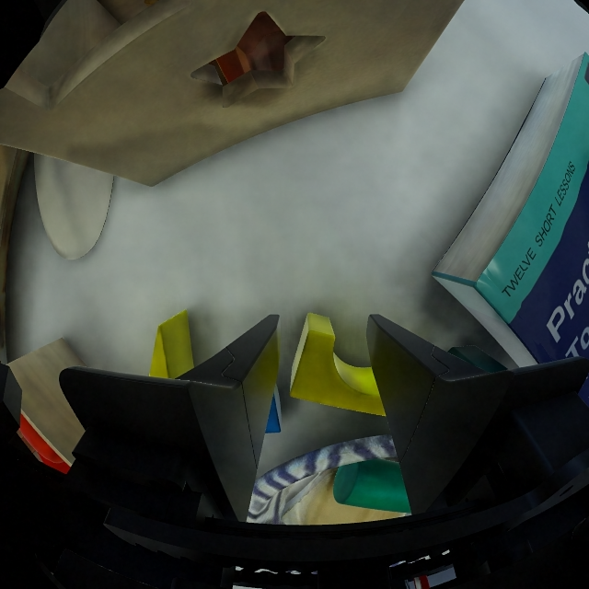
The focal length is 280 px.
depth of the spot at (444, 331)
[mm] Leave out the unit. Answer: 132
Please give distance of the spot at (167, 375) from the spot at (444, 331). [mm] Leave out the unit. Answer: 136
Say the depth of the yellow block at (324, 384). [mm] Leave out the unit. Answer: 106
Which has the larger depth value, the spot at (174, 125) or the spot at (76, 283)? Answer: spot at (76, 283)
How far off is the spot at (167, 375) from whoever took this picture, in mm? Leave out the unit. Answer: 111
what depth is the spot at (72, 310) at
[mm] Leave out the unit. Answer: 139
